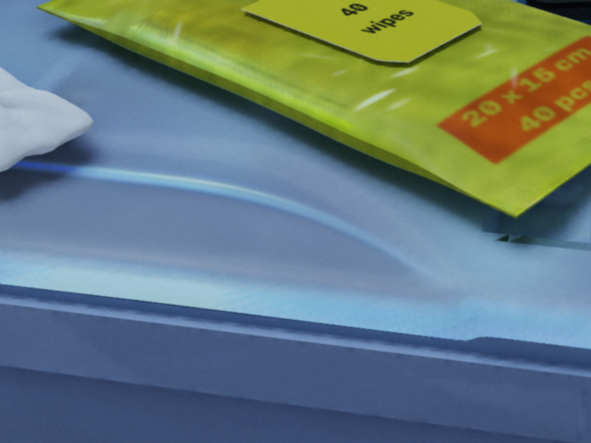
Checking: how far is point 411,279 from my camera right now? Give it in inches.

15.5

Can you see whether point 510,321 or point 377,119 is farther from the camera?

point 377,119

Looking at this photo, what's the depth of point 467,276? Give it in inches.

15.3

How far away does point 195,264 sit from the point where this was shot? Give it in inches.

15.9

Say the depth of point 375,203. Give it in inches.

16.9

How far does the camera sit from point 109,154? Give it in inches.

18.3

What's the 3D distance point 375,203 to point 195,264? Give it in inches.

2.7

